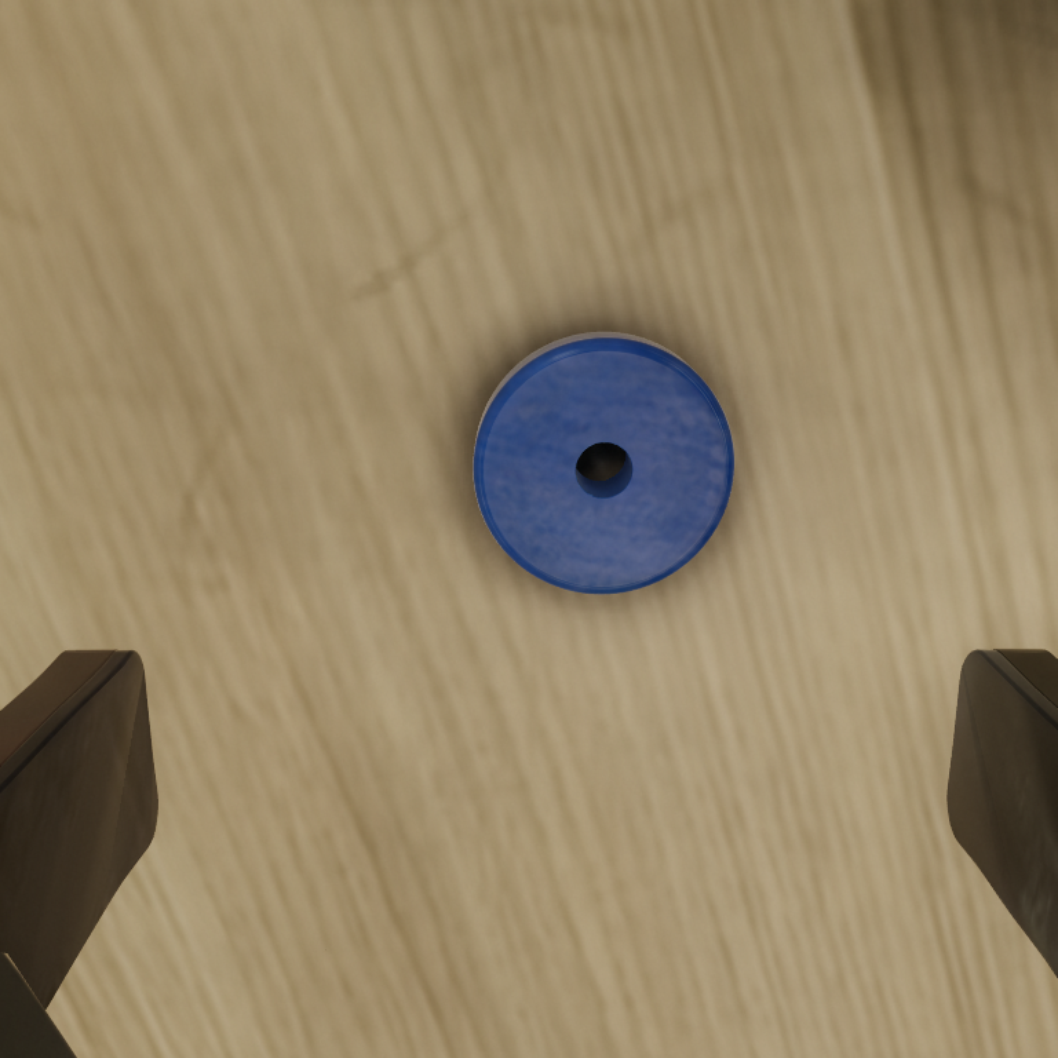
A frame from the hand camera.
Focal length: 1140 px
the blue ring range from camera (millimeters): 162
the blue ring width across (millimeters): 37
